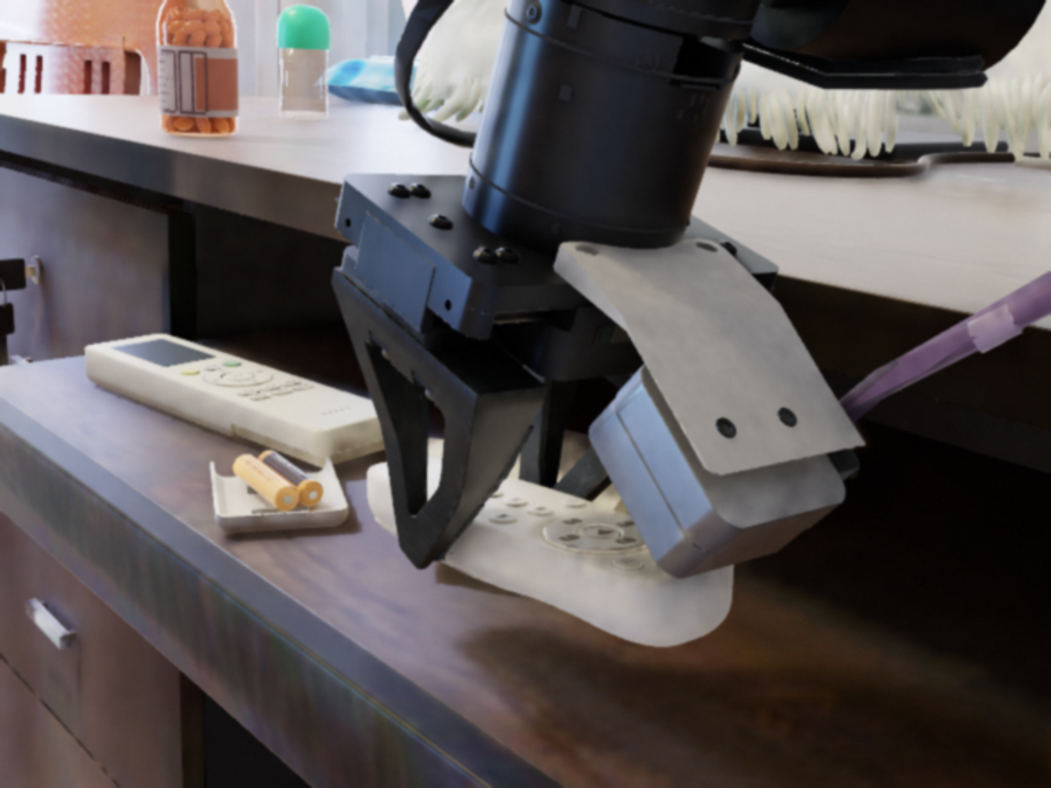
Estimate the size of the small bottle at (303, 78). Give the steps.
Actual span ≈ 5.1 cm
Edge pixels: (303, 49), (303, 119)
Span in the image = 119 − 49 = 70 px
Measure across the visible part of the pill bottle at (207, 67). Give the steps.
Actual span ≈ 4.6 cm
Edge pixels: (157, 69), (237, 67)
Span in the image = √((237 − 157)² + (69 − 67)²) = 80 px
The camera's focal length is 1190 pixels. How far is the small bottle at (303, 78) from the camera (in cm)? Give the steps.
Distance from the camera = focal length × actual span / span in the image = 1190 × 5.1 / 70 = 86.7 cm
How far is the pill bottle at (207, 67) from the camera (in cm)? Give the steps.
Distance from the camera = focal length × actual span / span in the image = 1190 × 4.6 / 80 = 68.4 cm
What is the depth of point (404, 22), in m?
1.42
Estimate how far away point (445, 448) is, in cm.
29.3
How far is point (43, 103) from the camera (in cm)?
94.9
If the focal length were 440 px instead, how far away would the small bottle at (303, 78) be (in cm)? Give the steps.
Distance from the camera = focal length × actual span / span in the image = 440 × 5.1 / 70 = 32.1 cm
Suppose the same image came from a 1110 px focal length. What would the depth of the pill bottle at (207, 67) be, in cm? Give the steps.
Distance from the camera = focal length × actual span / span in the image = 1110 × 4.6 / 80 = 63.8 cm
